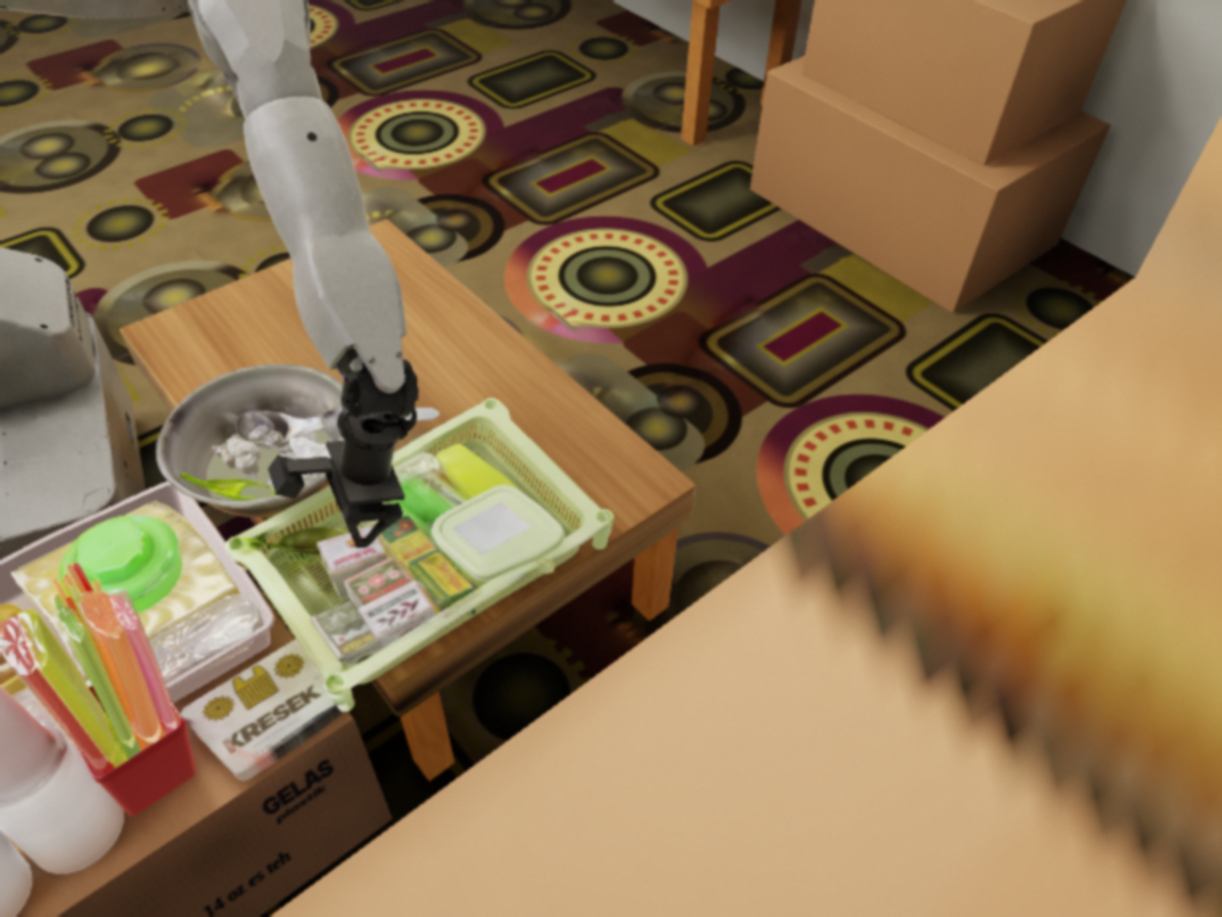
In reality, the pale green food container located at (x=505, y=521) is 0.14 metres wide.
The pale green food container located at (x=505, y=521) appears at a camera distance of 1.23 metres.
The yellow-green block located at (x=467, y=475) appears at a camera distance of 1.30 metres.
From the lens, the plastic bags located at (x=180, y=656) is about 1.12 metres away.
